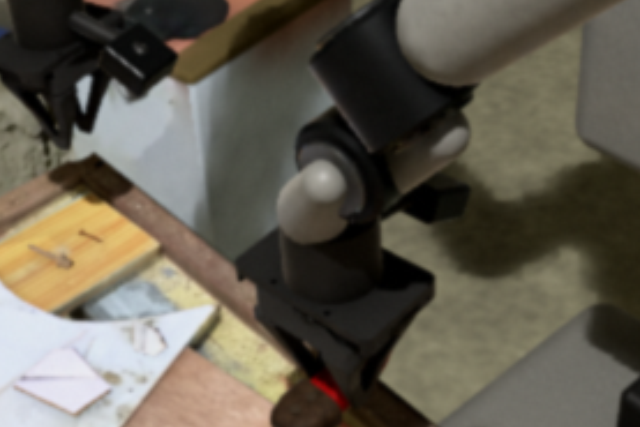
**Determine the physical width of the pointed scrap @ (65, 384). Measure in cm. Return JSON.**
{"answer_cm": 4.4}

